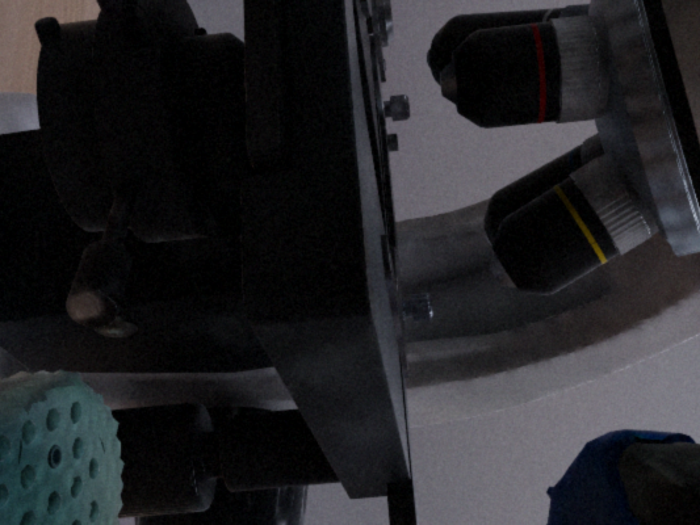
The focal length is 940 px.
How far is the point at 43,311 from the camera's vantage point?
229 millimetres

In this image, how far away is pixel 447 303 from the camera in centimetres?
33.1

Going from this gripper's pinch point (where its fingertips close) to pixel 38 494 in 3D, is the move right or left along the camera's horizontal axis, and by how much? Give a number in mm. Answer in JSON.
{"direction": "left", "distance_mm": 20}

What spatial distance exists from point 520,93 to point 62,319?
124 millimetres

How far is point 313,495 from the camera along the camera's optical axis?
125.7cm

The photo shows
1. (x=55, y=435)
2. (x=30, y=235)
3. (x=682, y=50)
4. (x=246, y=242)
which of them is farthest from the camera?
(x=30, y=235)

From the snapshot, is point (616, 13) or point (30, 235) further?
point (30, 235)

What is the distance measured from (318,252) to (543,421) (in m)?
1.144

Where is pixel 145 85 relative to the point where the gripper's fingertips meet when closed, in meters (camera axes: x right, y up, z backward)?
(-0.037, 0.051, -0.094)

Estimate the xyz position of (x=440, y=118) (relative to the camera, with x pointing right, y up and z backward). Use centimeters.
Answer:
(11.0, 17.5, -114.0)

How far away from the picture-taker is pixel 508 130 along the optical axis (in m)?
1.139

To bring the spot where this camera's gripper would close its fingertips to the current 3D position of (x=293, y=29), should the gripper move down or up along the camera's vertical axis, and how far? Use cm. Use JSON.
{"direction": "up", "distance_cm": 5.1}

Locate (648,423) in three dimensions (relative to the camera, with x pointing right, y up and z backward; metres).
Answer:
(0.386, -0.208, -1.214)

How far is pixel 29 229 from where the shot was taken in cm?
24.0

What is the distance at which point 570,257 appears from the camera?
0.203m

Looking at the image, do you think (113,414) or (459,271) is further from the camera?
(459,271)

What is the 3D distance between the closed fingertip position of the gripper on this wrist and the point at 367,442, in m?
0.105

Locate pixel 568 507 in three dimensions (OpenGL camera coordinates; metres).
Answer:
(0.018, -0.020, -0.078)

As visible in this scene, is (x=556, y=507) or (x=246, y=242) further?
(x=246, y=242)

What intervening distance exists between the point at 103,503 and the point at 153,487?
0.156 metres

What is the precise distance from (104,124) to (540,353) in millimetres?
154

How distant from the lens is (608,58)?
0.621 ft

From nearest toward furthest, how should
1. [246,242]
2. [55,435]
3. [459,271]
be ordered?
1. [55,435]
2. [246,242]
3. [459,271]

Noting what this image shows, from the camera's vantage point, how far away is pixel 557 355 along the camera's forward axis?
0.277 meters

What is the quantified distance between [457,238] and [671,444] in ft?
0.783

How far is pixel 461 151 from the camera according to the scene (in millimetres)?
1147

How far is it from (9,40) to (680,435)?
46.8cm
